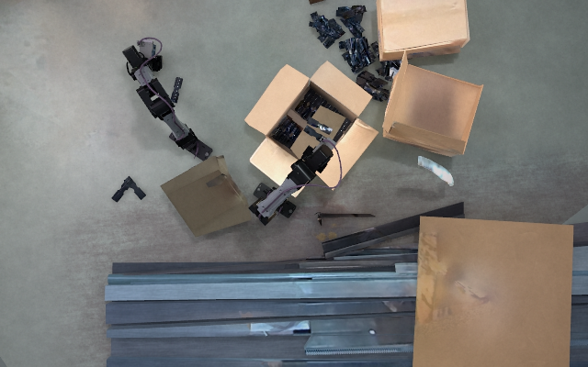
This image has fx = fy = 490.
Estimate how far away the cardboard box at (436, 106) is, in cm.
207.8
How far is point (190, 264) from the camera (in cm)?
222.3
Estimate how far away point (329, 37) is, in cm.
228.1
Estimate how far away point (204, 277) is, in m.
2.164
